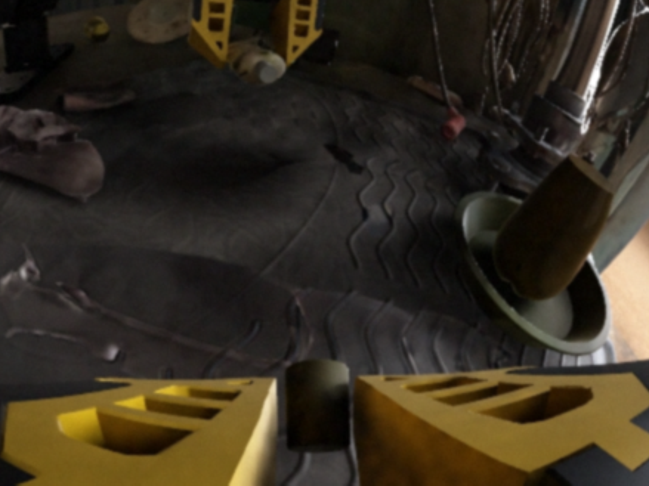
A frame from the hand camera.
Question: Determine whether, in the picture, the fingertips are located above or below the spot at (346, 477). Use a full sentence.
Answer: The fingertips appear above the spot at (346, 477) in the picture.

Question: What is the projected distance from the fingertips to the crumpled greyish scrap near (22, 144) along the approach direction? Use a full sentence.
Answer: The crumpled greyish scrap near (22, 144) lies ahead of the gripper tips, along the gripper axis, by 0.099m.

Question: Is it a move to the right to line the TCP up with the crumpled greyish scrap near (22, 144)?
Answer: no

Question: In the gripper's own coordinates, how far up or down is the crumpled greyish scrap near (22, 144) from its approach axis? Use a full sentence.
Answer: The up/down move of the end effector in its own frame that lines it up with the crumpled greyish scrap near (22, 144) is 0.085m up.

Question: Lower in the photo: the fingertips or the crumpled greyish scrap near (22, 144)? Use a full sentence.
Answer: The fingertips are lower in the photo.

